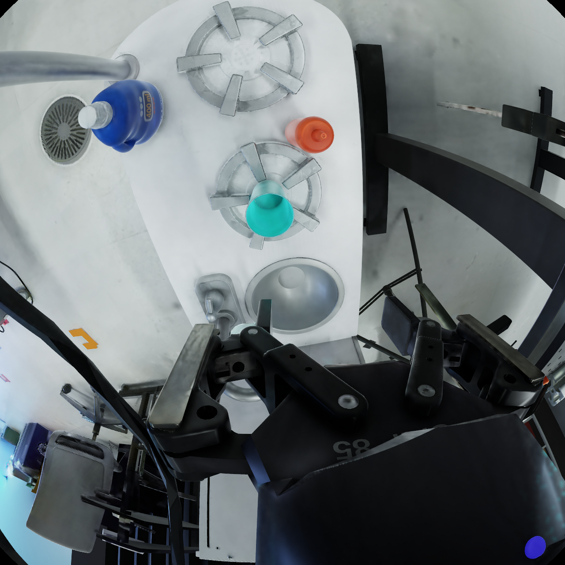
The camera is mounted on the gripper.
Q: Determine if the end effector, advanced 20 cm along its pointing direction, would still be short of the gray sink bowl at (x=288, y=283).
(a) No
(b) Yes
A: (b)
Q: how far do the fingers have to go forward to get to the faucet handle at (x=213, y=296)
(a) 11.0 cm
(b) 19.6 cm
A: (b)
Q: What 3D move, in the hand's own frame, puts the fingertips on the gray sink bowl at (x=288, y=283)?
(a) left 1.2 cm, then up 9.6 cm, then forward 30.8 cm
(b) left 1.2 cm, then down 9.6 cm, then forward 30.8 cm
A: (b)
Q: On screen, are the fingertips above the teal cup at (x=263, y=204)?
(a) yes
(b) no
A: (b)
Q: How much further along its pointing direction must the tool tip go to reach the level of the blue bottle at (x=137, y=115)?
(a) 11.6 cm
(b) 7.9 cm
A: (b)
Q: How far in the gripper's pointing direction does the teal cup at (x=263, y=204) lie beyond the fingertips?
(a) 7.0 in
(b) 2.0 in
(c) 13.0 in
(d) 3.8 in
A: (a)
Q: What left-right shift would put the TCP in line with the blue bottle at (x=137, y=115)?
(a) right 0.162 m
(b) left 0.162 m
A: (b)
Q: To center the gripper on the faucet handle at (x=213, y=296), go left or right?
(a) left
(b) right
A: (a)
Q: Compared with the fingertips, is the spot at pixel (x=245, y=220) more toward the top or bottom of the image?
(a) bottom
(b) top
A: (b)
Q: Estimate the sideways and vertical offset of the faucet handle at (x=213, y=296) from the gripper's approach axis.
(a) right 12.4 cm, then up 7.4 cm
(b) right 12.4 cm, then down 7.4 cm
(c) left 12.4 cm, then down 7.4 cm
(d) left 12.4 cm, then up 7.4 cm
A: (c)
